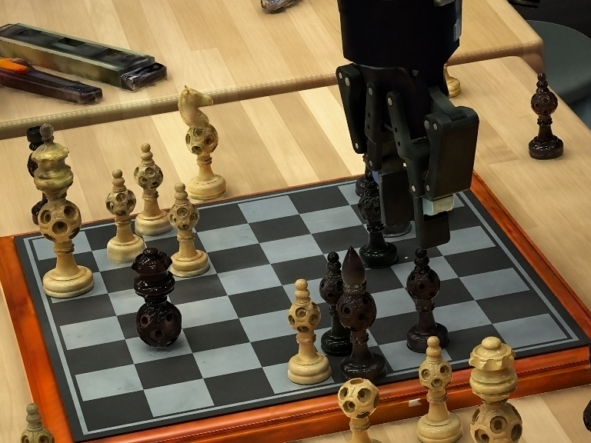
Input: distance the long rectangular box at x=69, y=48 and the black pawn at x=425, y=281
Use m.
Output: Close to 0.74 meters.
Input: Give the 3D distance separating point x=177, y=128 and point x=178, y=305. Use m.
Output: Around 0.40 meters, point to point.
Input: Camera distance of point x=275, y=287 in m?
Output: Point x=275, y=287 sits about 1.67 meters away.
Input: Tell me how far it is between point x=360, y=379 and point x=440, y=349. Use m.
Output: Roughly 0.06 meters in a straight line.
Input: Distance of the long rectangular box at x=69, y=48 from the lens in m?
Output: Somewhere near 2.20 meters.
